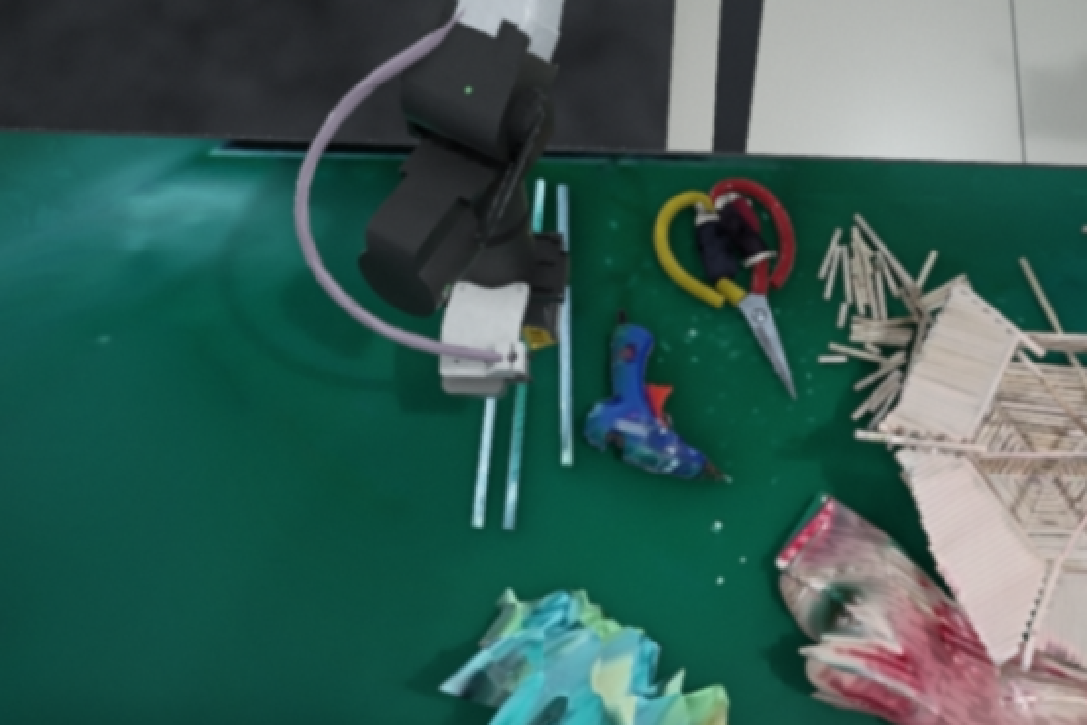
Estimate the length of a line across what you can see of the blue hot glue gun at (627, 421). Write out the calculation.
True span ≈ 6.6 cm
Edges: (589, 443), (664, 402)
Apparent span = √((664 − 589)² + (443 − 402)²) = 85 px
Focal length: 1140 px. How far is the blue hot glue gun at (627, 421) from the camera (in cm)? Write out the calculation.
Depth = focal length × true span / apparent span = 1140 × 6.6 / 85 = 88.5 cm
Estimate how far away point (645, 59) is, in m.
1.876
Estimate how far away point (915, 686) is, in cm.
76.1
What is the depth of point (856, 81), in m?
1.854
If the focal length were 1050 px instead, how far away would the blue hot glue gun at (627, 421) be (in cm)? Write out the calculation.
Depth = focal length × true span / apparent span = 1050 × 6.6 / 85 = 81.5 cm
